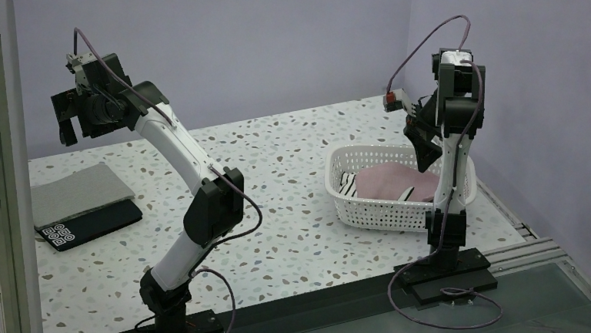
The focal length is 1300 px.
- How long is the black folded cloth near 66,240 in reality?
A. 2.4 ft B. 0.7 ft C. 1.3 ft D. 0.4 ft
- B.
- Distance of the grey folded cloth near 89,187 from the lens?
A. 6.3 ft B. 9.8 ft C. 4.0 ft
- B.
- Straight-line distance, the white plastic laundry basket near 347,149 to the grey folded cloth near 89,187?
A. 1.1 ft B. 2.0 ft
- B.
